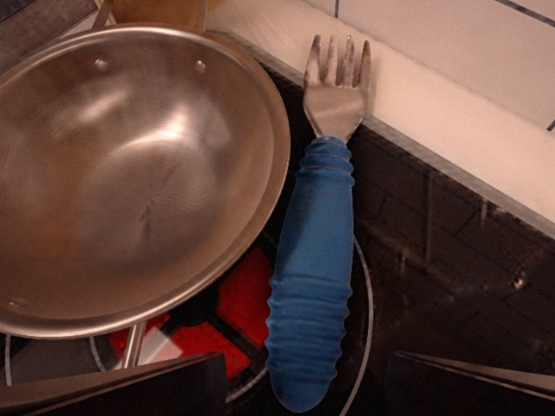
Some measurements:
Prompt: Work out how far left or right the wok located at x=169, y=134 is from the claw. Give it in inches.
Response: left by 1.9

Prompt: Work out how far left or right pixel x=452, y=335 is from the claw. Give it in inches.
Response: right by 1.7

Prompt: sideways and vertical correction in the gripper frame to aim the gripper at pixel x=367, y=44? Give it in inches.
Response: right by 1.0; up by 2.5

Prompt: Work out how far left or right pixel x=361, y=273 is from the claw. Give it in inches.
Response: right by 0.7

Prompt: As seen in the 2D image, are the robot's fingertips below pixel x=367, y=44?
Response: yes

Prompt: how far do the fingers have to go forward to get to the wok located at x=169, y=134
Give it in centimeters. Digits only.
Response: 7.5

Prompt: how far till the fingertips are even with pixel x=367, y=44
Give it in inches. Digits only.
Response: 4.1

